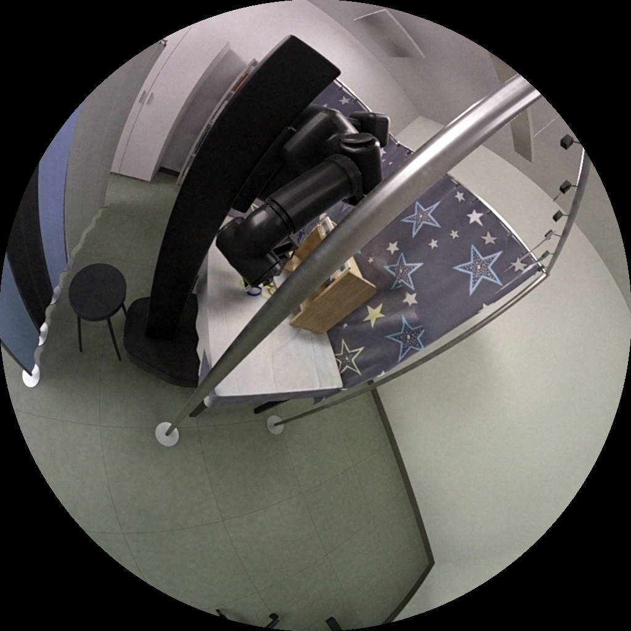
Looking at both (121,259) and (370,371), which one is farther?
(121,259)

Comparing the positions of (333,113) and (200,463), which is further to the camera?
(200,463)

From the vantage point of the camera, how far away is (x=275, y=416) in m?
1.426

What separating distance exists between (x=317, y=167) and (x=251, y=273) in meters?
0.229

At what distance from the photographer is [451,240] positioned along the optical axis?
2.267 ft

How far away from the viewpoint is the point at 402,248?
0.839m

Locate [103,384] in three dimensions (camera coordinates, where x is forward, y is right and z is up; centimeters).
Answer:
(75.4, -117.8, -38.5)

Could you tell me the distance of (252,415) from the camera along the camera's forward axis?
1331mm

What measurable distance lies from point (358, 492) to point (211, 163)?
88.40 inches

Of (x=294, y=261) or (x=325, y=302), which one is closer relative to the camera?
(x=325, y=302)

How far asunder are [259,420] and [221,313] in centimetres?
93.3

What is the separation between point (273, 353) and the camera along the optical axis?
0.816 metres

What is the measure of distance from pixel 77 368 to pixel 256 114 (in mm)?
1454

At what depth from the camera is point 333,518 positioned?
114.3 cm

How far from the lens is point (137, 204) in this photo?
58.74 inches

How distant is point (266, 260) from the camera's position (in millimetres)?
368

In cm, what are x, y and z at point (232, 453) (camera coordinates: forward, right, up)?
(108.1, -50.6, -84.2)
